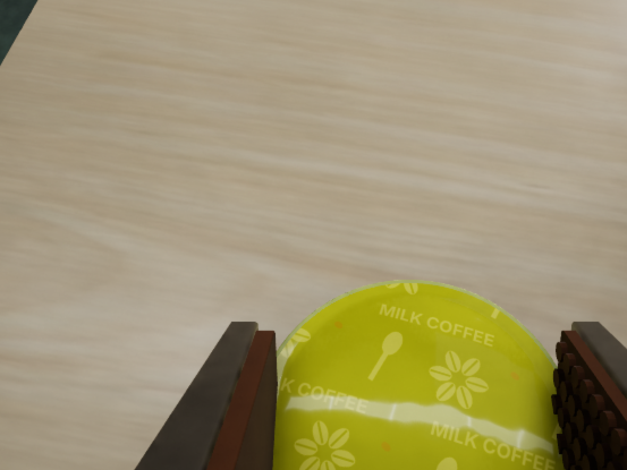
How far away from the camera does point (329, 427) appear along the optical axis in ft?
0.332

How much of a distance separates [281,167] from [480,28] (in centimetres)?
9.2

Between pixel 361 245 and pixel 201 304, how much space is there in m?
0.050

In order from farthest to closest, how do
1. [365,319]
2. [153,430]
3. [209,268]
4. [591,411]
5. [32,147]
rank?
1. [32,147]
2. [209,268]
3. [153,430]
4. [365,319]
5. [591,411]

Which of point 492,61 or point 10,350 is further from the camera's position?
point 492,61

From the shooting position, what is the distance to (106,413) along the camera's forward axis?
0.175 m

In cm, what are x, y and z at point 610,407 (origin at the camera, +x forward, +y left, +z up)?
(8.0, -3.9, -2.3)

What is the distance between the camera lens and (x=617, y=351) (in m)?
0.090

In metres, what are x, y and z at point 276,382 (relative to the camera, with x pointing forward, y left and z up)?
(0.105, 0.006, -0.024)

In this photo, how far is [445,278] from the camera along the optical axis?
18.6cm

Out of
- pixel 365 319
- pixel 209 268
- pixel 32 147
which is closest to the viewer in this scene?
pixel 365 319

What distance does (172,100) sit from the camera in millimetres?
222

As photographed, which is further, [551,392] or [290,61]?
[290,61]

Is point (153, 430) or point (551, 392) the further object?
point (153, 430)

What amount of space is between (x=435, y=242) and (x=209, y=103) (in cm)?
9.2

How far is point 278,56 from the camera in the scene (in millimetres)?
229

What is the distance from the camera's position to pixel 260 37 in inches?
9.19

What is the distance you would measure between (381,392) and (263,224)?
0.338ft

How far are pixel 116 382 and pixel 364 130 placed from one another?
0.358 feet

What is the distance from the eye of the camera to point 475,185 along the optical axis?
20.0 centimetres

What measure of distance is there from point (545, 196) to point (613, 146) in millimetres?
32

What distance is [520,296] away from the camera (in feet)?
0.598

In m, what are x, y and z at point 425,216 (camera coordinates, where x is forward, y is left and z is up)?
(0.196, -0.035, 0.006)
